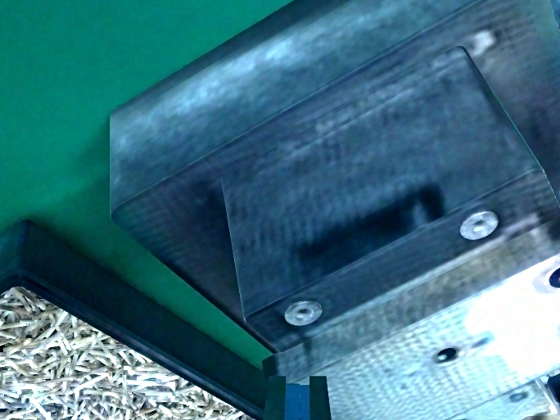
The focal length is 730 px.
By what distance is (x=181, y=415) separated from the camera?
42.2 cm

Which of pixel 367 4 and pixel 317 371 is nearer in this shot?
pixel 317 371

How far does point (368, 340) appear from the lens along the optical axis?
20.2cm

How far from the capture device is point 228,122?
0.769 ft

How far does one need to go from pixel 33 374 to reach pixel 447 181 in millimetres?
266

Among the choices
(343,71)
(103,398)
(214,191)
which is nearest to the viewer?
(343,71)

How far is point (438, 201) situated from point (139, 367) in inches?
9.24

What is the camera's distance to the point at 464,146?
19.3 cm

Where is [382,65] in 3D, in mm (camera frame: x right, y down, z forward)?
(31, -43, 217)

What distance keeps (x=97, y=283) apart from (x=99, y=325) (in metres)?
0.026

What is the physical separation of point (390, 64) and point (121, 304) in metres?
0.174

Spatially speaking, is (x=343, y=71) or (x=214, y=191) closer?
(x=343, y=71)

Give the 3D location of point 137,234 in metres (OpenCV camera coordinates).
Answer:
(-0.048, 0.008, 0.250)

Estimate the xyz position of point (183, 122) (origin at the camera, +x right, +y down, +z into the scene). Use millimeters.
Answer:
(-32, -30, 247)

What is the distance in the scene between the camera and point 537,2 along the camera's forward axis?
210 mm

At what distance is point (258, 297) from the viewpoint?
0.201 meters

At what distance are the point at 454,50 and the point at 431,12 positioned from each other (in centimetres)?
1.3

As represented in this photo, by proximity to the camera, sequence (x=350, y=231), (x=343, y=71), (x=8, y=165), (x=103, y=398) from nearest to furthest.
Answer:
(x=350, y=231)
(x=343, y=71)
(x=8, y=165)
(x=103, y=398)

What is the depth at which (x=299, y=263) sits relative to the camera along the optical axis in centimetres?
20.0

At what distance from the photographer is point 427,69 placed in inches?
8.54

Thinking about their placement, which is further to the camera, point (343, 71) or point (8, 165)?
point (8, 165)

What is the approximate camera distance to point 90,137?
286 millimetres

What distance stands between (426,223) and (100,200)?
0.167m
